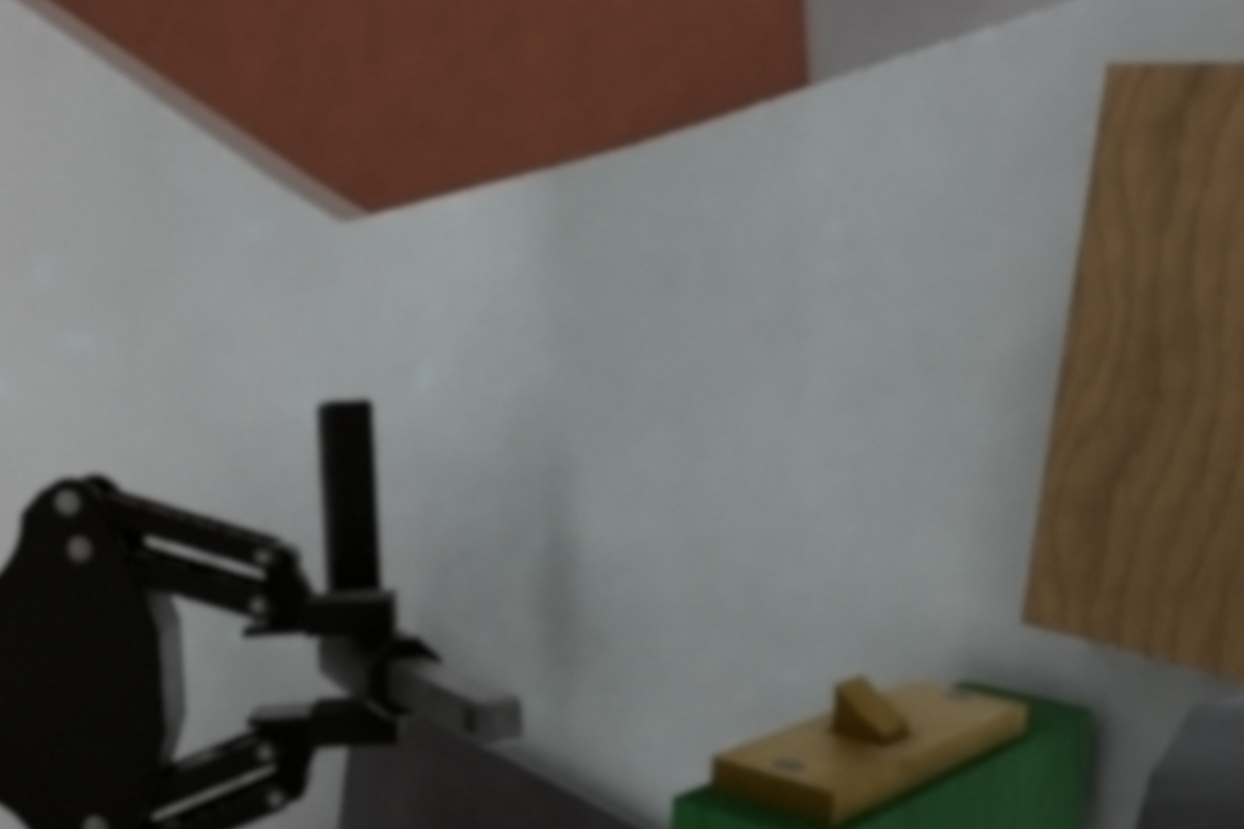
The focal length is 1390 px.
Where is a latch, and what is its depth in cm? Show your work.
Location: (859, 701)
Edge pixels: (832, 710), (896, 710)
Apparent span = 896 - 832 = 64 px
Actual span ≈ 1.3 cm
Distance = focal length · actual span / apparent span = 1390 · 1.3 / 64 = 28.2 cm
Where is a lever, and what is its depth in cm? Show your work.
Location: (353, 667)
Edge pixels: (405, 717), (440, 655)
Apparent span = √((440 - 405)² + (717 - 655)²) = 71 px
Actual span ≈ 1.5 cm
Distance = focal length · actual span / apparent span = 1390 · 1.5 / 71 = 29.4 cm
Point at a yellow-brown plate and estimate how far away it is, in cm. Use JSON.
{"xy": [793, 761], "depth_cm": 24.5}
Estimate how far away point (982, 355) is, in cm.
33.3
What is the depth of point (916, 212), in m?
0.34
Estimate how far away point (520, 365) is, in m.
0.43
